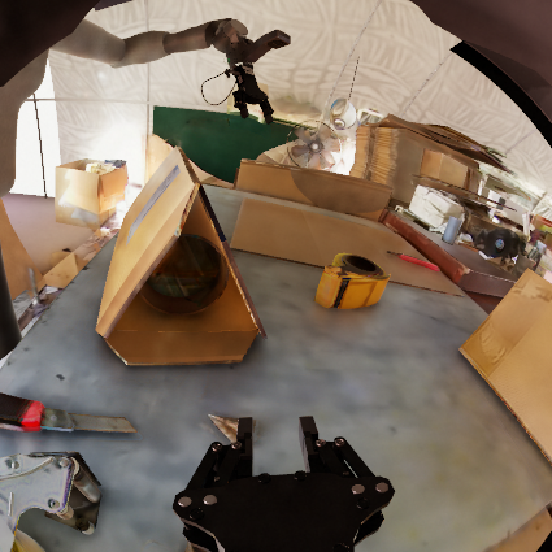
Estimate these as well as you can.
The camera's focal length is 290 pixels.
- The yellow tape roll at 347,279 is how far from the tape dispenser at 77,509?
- Close to 46.7 centimeters.
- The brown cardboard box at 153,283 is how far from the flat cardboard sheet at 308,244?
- Close to 45.5 centimeters.
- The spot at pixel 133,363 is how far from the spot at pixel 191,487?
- Close to 21.4 centimeters.
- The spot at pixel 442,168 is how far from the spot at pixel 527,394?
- Close to 109.8 centimeters.
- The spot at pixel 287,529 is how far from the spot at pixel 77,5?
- Close to 13.0 centimeters.
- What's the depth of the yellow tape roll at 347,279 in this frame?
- 48.2 centimeters or so.
